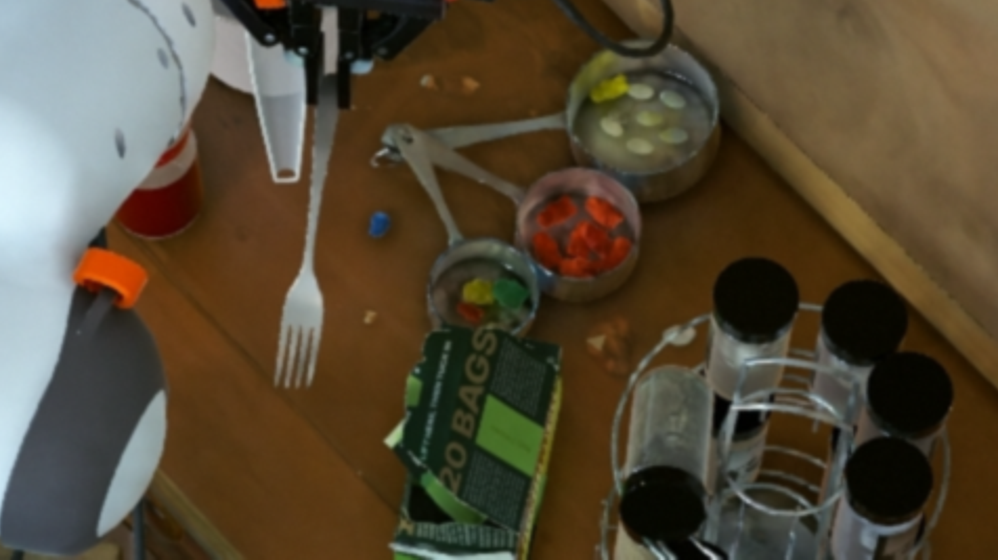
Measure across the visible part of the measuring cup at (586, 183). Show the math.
Physical size: about 16.5 cm
Edge pixels: (448, 234), (718, 136)
Size in the image = sqrt((718 - 448)^2 + (234 - 136)^2) = 287 px
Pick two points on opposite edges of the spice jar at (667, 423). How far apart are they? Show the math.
Physical size: about 4.1 cm
Edge pixels: (631, 420), (710, 428)
Size in the image = sqrt((710 - 631)^2 + (428 - 420)^2) = 79 px
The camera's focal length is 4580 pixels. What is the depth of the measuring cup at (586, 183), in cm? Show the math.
Distance = focal length * physical size / size in the image = 4580 * 16.5 / 287 = 263.3 cm
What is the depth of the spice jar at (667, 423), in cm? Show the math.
Distance = focal length * physical size / size in the image = 4580 * 4.1 / 79 = 237.7 cm
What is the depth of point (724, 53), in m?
2.617
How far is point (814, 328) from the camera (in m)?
2.615
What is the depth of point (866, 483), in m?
2.319
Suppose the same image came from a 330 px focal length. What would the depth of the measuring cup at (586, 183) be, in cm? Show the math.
Distance = focal length * physical size / size in the image = 330 * 16.5 / 287 = 19.0 cm
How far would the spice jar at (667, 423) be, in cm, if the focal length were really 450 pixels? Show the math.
Distance = focal length * physical size / size in the image = 450 * 4.1 / 79 = 23.4 cm
